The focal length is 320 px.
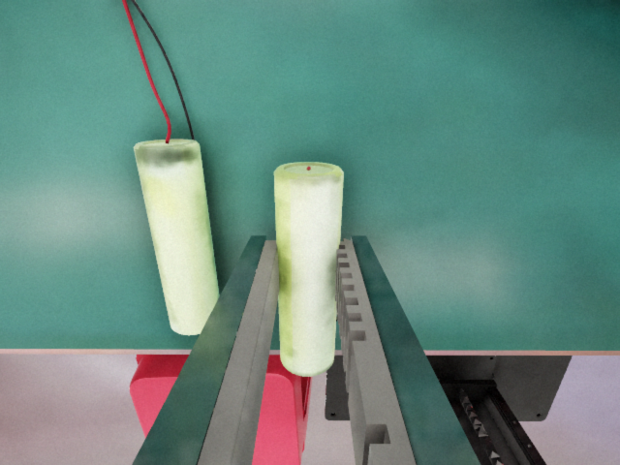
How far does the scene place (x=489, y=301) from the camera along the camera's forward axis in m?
0.103

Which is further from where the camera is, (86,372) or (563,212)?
(86,372)

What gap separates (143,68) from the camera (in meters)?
0.077

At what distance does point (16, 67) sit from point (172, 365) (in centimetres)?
51.7

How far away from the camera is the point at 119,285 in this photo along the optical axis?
9.9 cm

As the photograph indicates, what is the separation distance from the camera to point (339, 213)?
0.068 meters

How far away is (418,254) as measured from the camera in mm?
96

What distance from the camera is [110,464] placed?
127.3cm

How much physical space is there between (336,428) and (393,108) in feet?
4.473

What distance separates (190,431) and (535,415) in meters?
0.949

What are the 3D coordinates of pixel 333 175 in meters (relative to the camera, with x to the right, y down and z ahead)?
(0.005, -0.011, 0.063)

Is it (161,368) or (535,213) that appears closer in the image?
(535,213)

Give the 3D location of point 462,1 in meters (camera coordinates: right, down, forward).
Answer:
(0.034, -0.052, 0.072)

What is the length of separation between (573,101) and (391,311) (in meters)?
0.076

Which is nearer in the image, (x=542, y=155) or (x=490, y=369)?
(x=542, y=155)

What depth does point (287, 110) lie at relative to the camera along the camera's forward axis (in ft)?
0.265

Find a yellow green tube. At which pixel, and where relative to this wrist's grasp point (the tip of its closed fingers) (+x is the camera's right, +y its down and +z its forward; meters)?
(305, 354), offset (-0.001, 0.022, 0.001)

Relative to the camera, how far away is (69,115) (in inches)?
3.17
